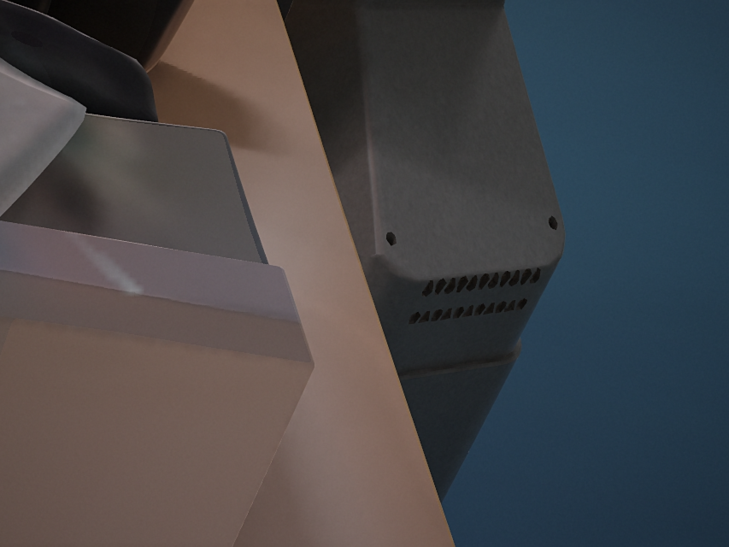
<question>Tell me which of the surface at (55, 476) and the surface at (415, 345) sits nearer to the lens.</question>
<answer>When the surface at (55, 476) and the surface at (415, 345) are compared by distance to the camera, the closer is the surface at (55, 476).</answer>
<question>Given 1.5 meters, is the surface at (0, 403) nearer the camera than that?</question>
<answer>Yes</answer>
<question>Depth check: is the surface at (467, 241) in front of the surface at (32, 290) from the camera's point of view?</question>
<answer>No</answer>
